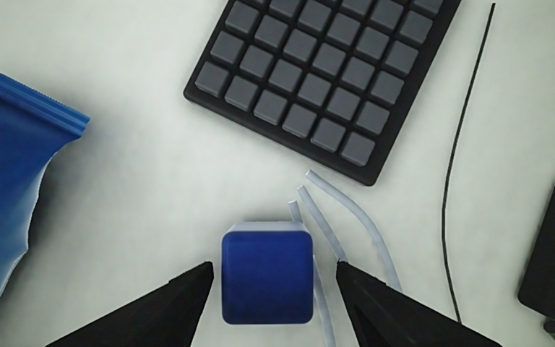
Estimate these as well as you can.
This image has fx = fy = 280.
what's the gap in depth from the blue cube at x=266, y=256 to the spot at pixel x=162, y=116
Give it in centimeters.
4.4 cm
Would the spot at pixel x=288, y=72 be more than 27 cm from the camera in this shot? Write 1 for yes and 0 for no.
0
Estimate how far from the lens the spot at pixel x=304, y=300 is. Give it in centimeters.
13.5 cm
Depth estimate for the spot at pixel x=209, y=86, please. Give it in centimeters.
15.6 cm
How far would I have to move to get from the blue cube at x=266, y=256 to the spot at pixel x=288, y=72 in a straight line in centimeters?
9.9 cm
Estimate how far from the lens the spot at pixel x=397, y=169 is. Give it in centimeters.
18.0 cm
